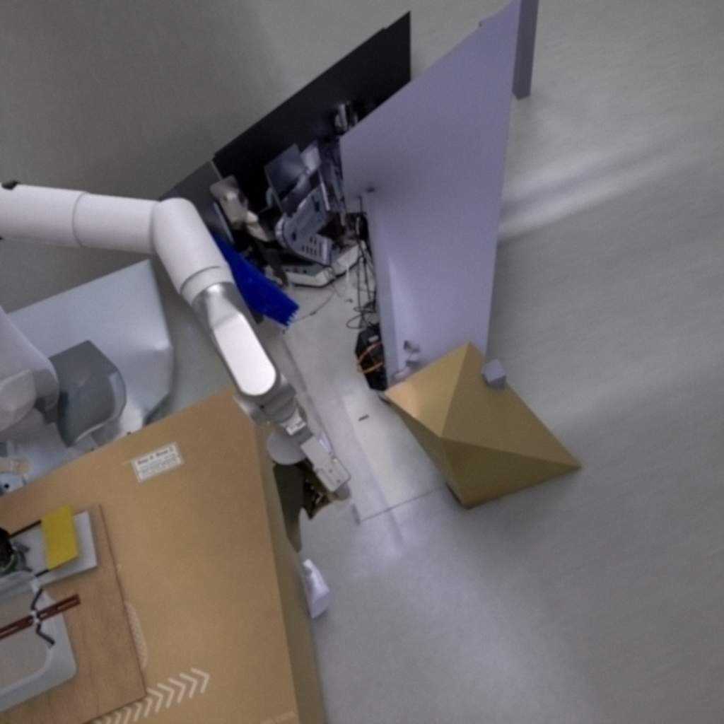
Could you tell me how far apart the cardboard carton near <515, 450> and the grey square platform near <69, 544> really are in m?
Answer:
0.89 m
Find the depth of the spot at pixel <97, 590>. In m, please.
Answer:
1.55 m
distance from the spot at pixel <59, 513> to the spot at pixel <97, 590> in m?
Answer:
0.16 m
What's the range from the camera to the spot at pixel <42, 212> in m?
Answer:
1.32 m
